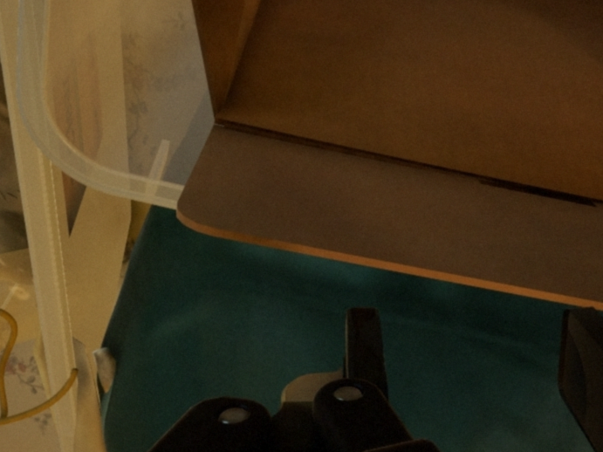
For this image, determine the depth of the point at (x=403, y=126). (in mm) 309 millimeters
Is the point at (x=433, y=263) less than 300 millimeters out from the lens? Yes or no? Yes
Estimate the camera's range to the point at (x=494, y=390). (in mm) 331 millimeters
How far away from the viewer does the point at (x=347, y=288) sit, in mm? 352 millimeters
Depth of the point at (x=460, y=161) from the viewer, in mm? 299 millimeters
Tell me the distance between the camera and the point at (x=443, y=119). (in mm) 319 millimeters
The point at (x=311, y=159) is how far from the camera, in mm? 278 millimeters
